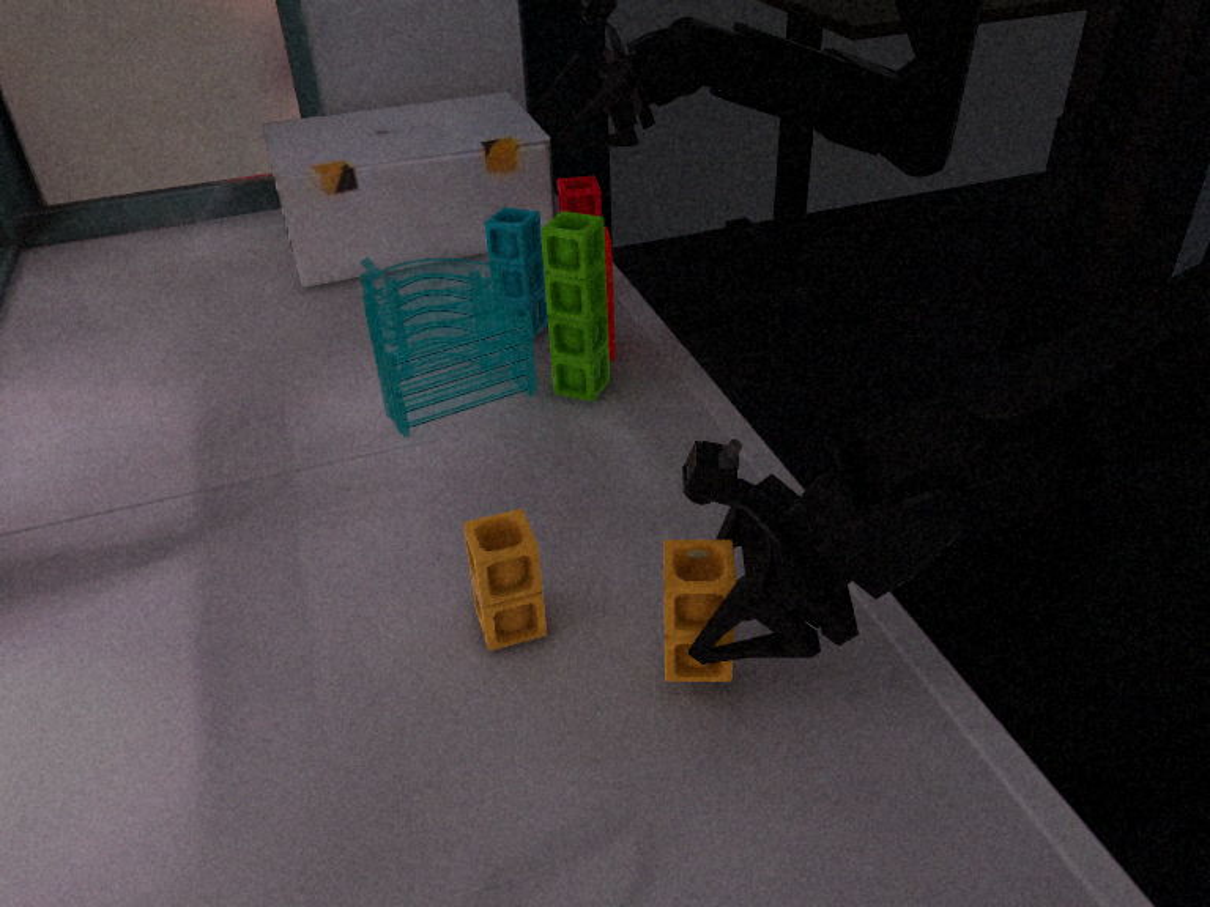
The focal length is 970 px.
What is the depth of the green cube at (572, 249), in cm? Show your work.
Actual size ≈ 6.2 cm
Endpoints: (572, 212), (572, 276)
Apparent size = 276 − 212 = 64 px
Depth = focal length × actual size / apparent size = 970 × 6.2 / 64 = 94.0 cm
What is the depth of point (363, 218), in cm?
117.2
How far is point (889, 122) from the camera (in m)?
1.128
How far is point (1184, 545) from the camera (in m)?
1.394
